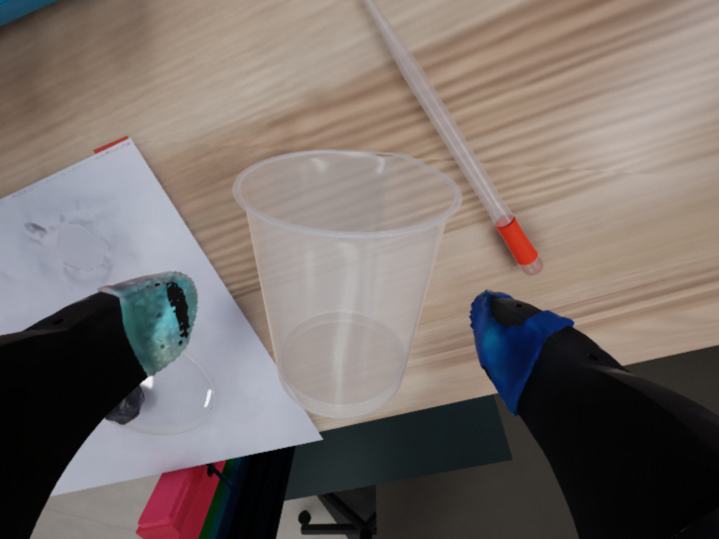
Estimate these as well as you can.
Depth-wise, of the point at (516,449) and the clear dropper at (419,81), the nearer is the clear dropper at (419,81).
Of the two, the point at (127,299) and the clear cup at (364,222), the farther is the clear cup at (364,222).
Between the point at (207,524) and the point at (105,45), the object deeper in the scene is the point at (207,524).
